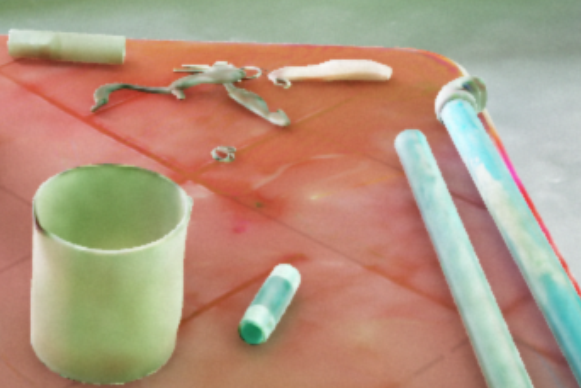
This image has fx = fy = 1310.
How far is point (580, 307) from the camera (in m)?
0.837
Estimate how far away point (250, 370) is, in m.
0.817
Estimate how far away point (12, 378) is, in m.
0.803
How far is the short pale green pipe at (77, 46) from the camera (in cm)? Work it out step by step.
Real span ≈ 10.6 cm
Edge pixels: (8, 42), (125, 50)
Apparent span = √((125 - 8)² + (50 - 42)²) = 117 px
Depth = focal length × real span / apparent span = 1310 × 10.6 / 117 = 118.7 cm
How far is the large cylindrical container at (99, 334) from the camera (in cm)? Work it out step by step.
Real span ≈ 13.7 cm
Edge pixels: (108, 384), (112, 163)
Apparent span = √((112 - 108)² + (384 - 163)²) = 221 px
Depth = focal length × real span / apparent span = 1310 × 13.7 / 221 = 81.2 cm
